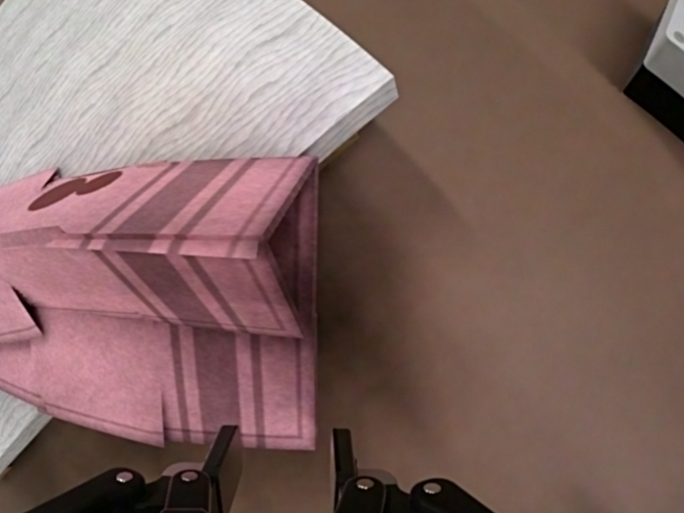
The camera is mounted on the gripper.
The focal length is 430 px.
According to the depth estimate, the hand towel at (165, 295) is 6.0 inches from the camera.
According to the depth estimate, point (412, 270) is 9.1 inches from the camera.
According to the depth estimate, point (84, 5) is 8.8 inches from the camera.
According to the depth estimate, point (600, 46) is 8.6 inches from the camera.
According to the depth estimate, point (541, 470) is 7.9 inches from the camera.
